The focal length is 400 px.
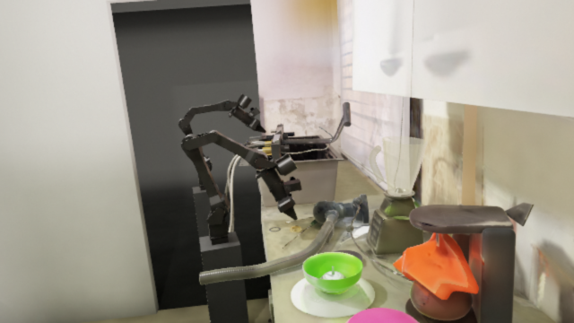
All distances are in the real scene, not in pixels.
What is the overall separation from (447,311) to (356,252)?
440 mm

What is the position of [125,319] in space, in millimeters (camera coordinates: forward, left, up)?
(2759, 1112, -1087)

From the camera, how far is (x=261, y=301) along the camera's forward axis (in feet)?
9.382

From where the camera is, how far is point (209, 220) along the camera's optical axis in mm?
1439

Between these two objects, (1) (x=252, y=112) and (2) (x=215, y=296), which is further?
(1) (x=252, y=112)

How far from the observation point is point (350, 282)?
100.1 centimetres

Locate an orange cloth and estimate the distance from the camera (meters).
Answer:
(438, 275), 0.828 meters

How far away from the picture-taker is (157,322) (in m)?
2.699

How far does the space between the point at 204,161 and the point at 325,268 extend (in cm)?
58.1

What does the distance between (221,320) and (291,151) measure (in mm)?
1200

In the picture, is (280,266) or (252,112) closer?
(280,266)

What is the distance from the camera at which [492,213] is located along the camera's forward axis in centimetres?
85.9

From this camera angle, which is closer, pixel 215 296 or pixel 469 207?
pixel 469 207

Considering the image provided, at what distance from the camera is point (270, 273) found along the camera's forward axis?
3.953 feet

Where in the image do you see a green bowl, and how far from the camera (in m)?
(318,268), 1.125 m

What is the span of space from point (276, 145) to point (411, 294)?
0.946m

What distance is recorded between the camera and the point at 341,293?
1.040 metres

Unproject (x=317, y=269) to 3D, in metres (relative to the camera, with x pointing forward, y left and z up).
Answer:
(1.123, -0.086, -0.302)

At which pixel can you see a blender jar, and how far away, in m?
(406, 171), 1.232 m

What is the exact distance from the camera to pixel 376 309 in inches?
34.59
